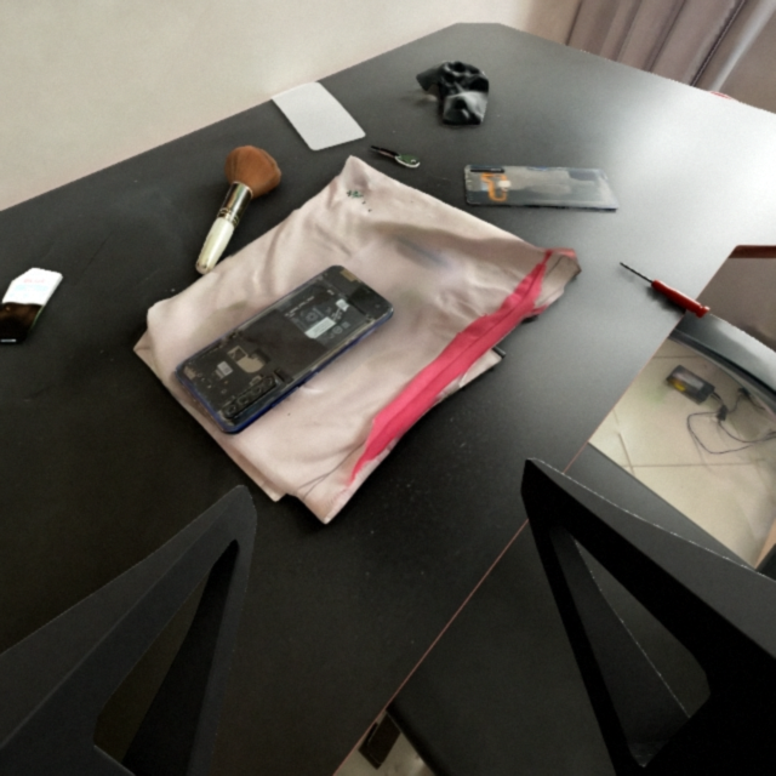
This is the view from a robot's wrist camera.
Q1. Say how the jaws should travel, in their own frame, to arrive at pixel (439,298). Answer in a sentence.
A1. In the end effector's own frame, reaching pixel (439,298) takes a move of 54 millimetres to the right, 12 millimetres down and 223 millimetres forward.

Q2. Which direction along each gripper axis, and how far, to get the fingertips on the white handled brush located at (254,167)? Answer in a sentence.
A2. In the gripper's own frame, the offset from the fingertips to the white handled brush located at (254,167) is 118 millimetres to the left, 83 millimetres up and 353 millimetres forward.

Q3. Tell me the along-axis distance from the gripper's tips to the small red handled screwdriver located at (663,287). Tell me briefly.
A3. Around 225 millimetres to go.

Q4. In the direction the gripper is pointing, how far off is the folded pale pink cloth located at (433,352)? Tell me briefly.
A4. 176 millimetres from the fingertips.

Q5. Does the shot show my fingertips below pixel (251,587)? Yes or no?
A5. No.

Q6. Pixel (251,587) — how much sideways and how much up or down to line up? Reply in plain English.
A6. 75 millimetres to the left and 121 millimetres down in the gripper's frame.

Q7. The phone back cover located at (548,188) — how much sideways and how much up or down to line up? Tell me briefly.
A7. Just 190 millimetres to the right and 64 millimetres up.

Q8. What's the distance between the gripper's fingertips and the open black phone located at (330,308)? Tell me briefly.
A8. Close to 212 millimetres.

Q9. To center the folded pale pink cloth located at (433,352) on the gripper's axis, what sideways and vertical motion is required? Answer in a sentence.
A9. The alignment correction needed for the folded pale pink cloth located at (433,352) in the gripper's own frame is 44 millimetres to the right and 39 millimetres down.

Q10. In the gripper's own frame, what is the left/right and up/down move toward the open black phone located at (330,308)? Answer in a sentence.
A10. The sideways and vertical offset from the gripper's axis to the open black phone located at (330,308) is 36 millimetres to the left and 14 millimetres down.

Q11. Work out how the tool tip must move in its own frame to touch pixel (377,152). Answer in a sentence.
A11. The TCP reaches pixel (377,152) after a tool-frame translation of 8 millimetres to the right, 99 millimetres up and 432 millimetres forward.

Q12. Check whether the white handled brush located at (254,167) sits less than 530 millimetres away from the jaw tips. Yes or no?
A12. Yes.

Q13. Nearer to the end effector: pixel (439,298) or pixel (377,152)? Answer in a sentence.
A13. Closer one's pixel (439,298).

